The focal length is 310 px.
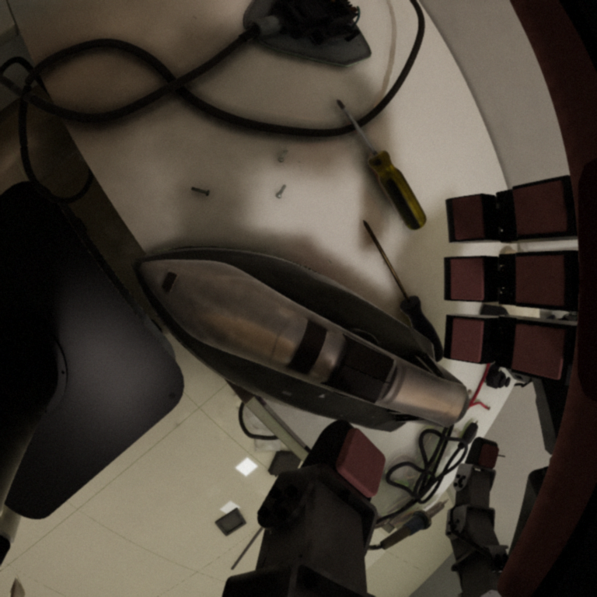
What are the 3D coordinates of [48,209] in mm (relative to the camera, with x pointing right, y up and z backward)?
(-432, 154, -394)

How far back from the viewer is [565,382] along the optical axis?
10.1cm

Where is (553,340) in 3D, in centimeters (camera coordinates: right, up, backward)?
(11.8, -2.0, -10.8)

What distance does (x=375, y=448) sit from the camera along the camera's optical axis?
107 mm

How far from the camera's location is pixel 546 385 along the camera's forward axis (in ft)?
0.45

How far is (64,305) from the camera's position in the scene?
431 mm

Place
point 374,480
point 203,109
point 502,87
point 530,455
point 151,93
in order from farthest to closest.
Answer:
point 530,455 > point 502,87 > point 203,109 > point 151,93 > point 374,480

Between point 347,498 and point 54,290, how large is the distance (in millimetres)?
557

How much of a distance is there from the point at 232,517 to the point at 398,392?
1.36 metres

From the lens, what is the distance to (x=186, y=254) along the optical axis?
0.649 ft

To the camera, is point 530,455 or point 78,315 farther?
point 530,455

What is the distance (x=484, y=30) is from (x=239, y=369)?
54.9cm

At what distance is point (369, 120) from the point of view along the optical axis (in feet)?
0.86

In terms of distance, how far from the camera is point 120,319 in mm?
485

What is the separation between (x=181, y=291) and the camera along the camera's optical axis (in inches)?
6.39

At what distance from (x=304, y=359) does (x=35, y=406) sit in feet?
1.35
